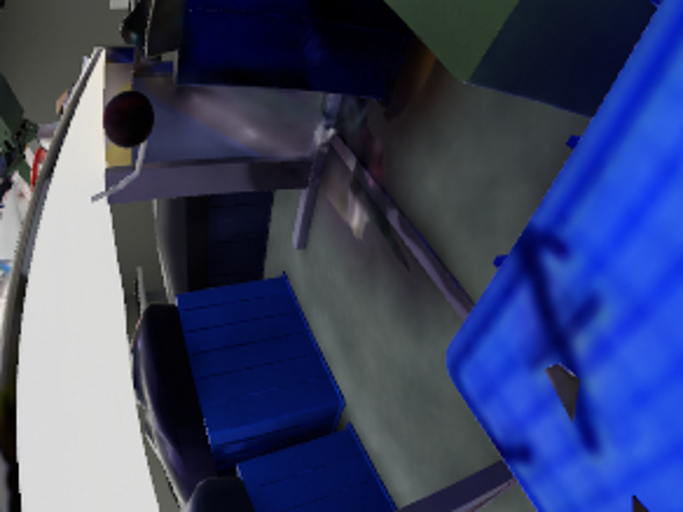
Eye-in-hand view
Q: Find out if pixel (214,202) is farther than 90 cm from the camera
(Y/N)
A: Y.
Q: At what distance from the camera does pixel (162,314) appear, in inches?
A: 57
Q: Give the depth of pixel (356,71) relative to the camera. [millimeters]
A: 889
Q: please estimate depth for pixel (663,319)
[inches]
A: 6
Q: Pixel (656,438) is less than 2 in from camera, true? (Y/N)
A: N.
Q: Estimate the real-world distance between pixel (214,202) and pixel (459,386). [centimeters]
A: 162
